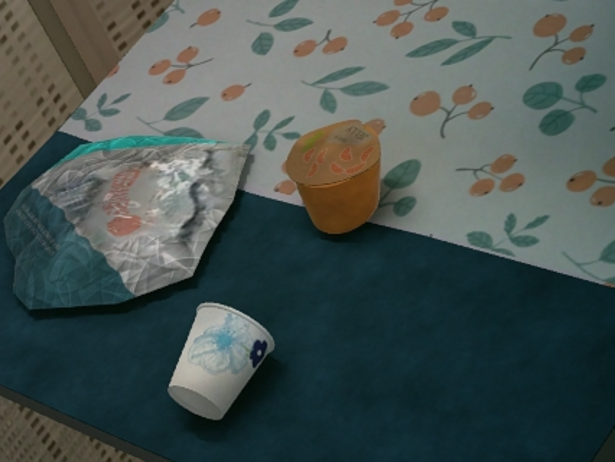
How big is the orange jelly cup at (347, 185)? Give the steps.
Real size ≈ 8.8 cm
Edges: (319, 128), (365, 220)
Size in the image = √((365 - 319)² + (220 - 128)²) = 103 px
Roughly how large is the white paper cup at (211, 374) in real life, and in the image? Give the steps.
Real size ≈ 8.9 cm
Edges: (193, 412), (243, 313)
Size in the image = √((243 - 193)² + (412 - 313)²) = 111 px
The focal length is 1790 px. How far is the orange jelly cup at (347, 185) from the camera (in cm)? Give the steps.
Distance from the camera = focal length × real size / size in the image = 1790 × 8.8 / 103 = 152.9 cm
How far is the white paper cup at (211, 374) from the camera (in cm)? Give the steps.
Distance from the camera = focal length × real size / size in the image = 1790 × 8.9 / 111 = 143.5 cm
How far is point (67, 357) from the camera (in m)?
1.48
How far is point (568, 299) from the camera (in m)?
1.30
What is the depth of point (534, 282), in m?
1.32
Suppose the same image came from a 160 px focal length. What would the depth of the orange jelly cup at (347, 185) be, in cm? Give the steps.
Distance from the camera = focal length × real size / size in the image = 160 × 8.8 / 103 = 13.7 cm
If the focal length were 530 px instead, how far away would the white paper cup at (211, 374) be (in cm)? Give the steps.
Distance from the camera = focal length × real size / size in the image = 530 × 8.9 / 111 = 42.5 cm
